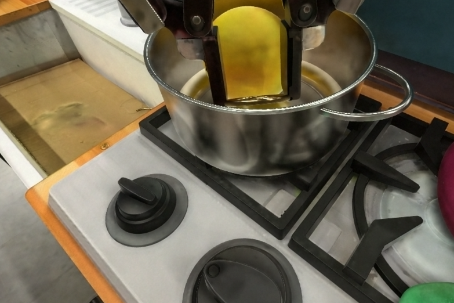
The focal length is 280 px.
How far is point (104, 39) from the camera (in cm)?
38.8
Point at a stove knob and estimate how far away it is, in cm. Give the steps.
Position in the image: (146, 212)
Edge pixels: (115, 205), (176, 205)
Size in pixels = 176 - 115 = 61 px
Real size ≈ 3.5 cm
Distance = focal length * real size / size in pixels = 280 * 3.5 / 61 = 16.1 cm
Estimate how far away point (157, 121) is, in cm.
22.4
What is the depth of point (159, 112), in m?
0.224
